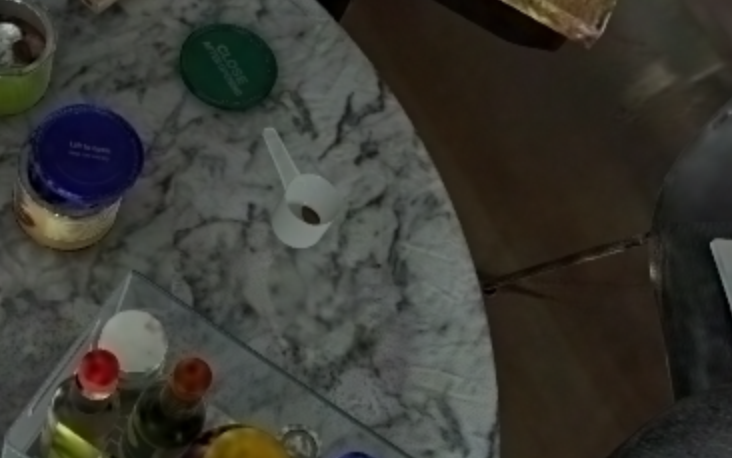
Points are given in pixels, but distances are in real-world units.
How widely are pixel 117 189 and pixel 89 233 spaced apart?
0.045m

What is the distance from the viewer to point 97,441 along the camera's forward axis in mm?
824

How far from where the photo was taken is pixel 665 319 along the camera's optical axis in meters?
1.500

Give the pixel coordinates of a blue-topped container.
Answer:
(95, 175)

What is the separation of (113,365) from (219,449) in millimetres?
84

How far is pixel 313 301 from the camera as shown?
1027 millimetres

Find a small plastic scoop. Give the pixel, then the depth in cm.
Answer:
(329, 209), 104.2 cm

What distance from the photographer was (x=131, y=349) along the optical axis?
2.793 ft

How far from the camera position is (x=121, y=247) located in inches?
39.13

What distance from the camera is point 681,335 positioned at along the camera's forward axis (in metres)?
1.490

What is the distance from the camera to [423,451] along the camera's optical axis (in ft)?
3.283

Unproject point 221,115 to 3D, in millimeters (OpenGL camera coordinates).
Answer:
(-125, 98, -1075)

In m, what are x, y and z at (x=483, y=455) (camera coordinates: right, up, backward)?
(0.091, -0.179, -1.015)

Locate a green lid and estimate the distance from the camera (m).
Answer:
(217,59), 1.093 m

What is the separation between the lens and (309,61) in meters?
1.128
